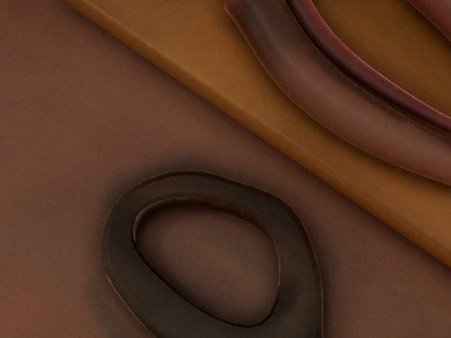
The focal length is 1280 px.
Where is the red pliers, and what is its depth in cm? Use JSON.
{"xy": [280, 36], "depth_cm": 31.7}
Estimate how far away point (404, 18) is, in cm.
33.5
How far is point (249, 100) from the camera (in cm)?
32.8
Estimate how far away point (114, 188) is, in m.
0.33
